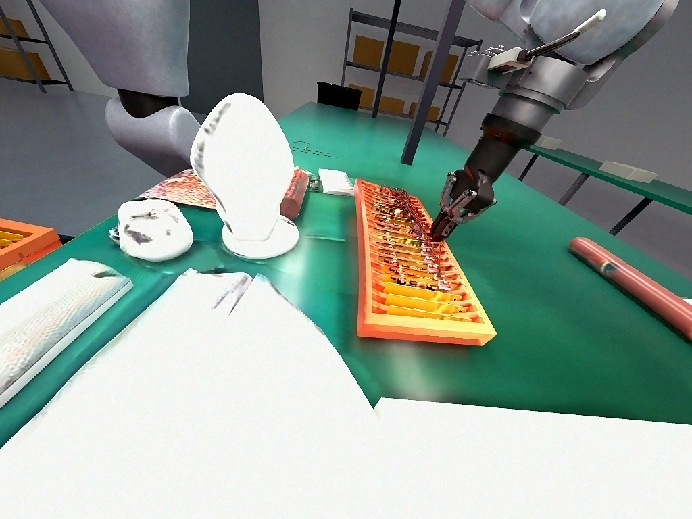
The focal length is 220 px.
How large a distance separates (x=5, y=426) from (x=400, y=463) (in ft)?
0.910

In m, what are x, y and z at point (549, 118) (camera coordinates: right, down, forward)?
(0.231, -0.160, 0.255)

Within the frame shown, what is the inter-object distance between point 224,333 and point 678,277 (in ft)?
3.094

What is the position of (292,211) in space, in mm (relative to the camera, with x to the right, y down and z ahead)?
(-101, -91, 422)

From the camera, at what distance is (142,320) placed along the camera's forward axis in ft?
0.748

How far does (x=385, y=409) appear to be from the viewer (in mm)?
178

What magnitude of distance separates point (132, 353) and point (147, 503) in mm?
134

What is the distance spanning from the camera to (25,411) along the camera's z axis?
0.168 metres

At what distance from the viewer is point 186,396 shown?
14.6 cm

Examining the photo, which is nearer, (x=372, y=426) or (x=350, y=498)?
(x=350, y=498)

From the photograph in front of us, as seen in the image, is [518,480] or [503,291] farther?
[503,291]

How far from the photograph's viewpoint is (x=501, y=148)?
0.906 ft

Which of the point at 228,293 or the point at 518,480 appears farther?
the point at 228,293

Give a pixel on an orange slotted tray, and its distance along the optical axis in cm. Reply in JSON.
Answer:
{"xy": [386, 326], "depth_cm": 23.5}

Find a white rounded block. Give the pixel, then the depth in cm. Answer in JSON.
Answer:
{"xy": [159, 240], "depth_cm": 28.2}

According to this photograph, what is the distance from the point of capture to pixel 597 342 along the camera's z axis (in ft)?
1.046

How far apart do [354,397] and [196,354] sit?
0.150 meters

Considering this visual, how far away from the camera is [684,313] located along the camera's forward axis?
1.168 ft

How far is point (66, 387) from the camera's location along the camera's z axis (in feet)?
0.576
